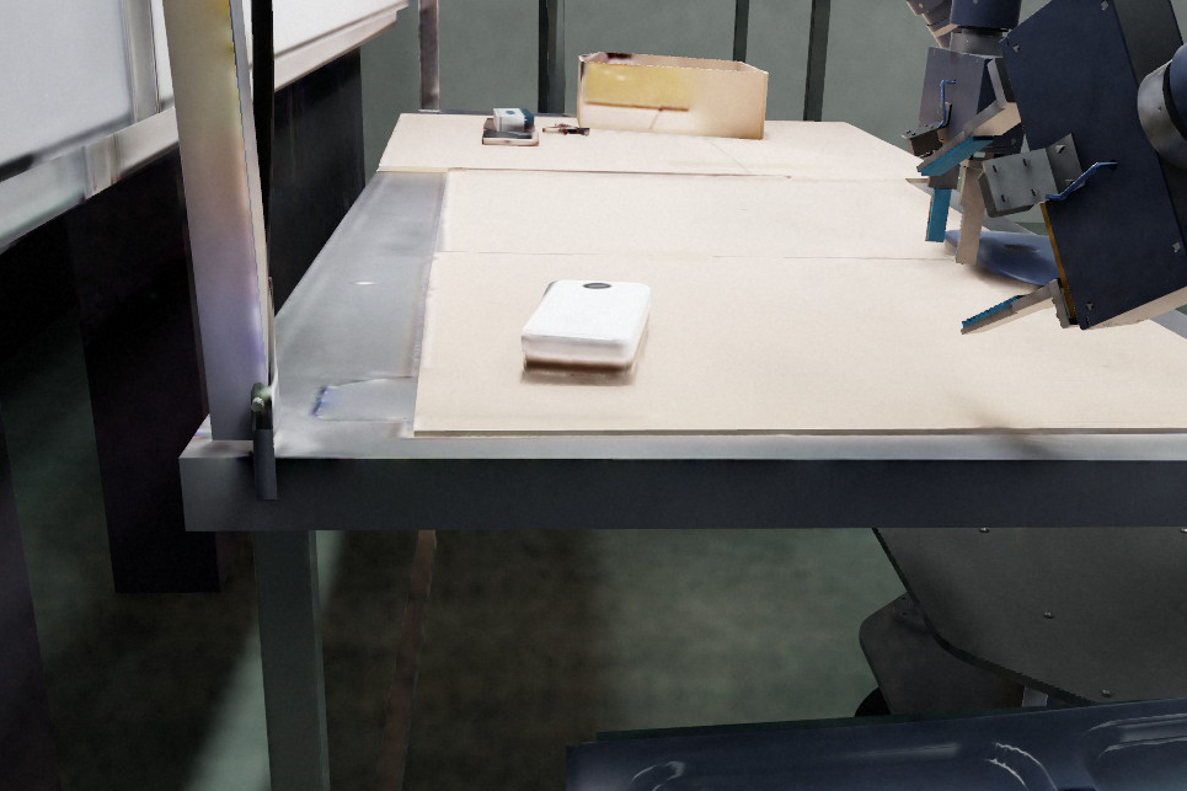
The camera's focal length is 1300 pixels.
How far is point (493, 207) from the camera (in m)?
1.321
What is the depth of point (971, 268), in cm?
114.9
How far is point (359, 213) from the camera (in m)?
1.272
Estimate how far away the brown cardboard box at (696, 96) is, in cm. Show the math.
Physical size ≈ 28.0 cm
Edge pixels: (578, 89), (766, 101)
Size in the image = √((766 - 578)² + (101 - 89)²) = 188 px
Depth = focal length × physical size / size in the image = 1300 × 28.0 / 188 = 193.6 cm
